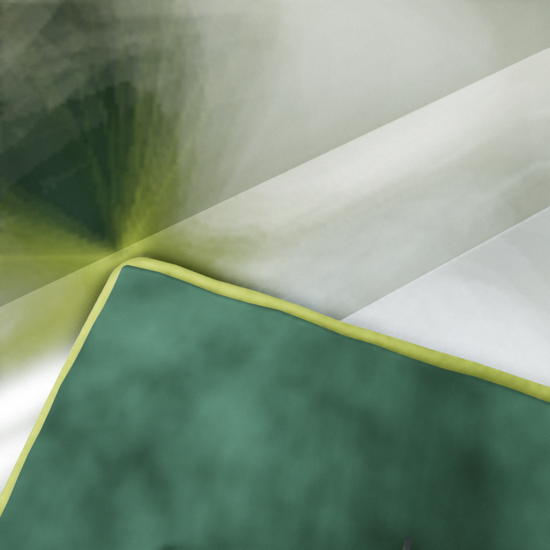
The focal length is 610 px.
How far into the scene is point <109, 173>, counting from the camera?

I'd say 102 mm.

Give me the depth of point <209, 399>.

Looks like 109 mm.

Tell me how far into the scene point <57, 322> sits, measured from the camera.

That's 126 mm.

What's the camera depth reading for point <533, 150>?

Roughly 160 mm.

